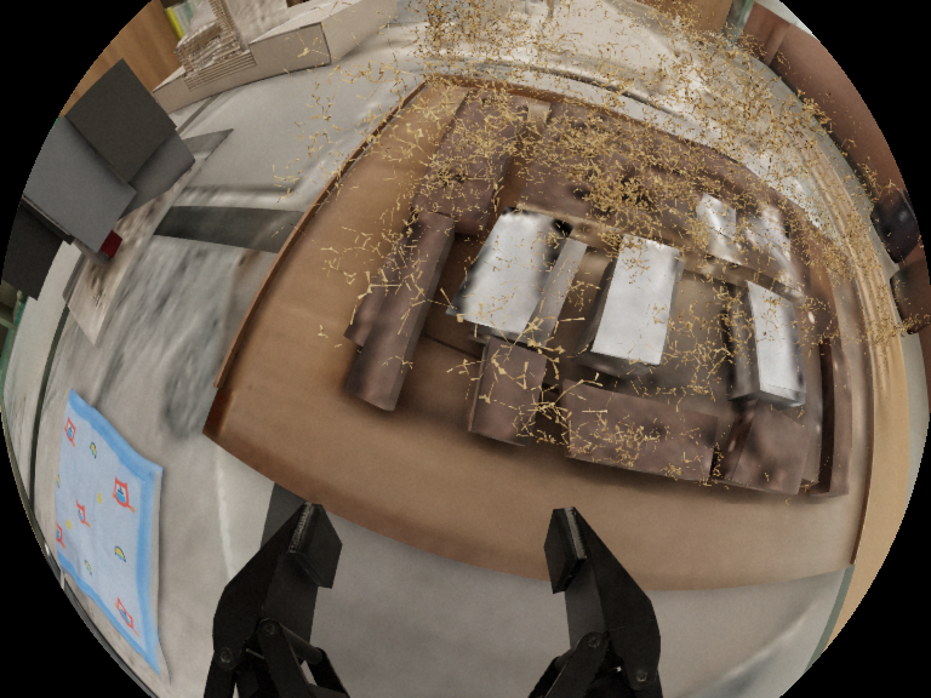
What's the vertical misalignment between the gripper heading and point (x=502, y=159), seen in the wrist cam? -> up by 13 centimeters
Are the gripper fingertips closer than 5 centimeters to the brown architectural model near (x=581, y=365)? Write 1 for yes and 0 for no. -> 0
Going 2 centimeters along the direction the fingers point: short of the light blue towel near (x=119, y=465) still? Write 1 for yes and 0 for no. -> 1
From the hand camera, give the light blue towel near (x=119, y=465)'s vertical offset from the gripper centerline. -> down by 7 centimeters
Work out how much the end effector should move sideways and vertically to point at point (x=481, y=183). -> right by 2 centimeters / up by 11 centimeters
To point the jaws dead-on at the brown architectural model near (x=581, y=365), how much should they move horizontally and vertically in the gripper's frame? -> right by 8 centimeters / up by 1 centimeter
